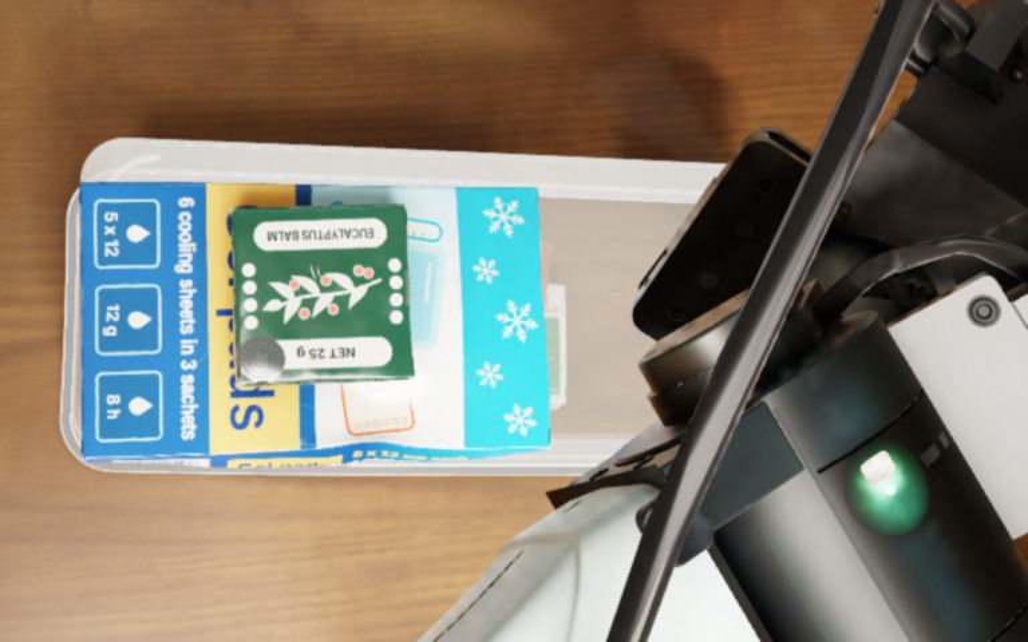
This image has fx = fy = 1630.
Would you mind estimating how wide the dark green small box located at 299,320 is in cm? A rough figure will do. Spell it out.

Six centimetres

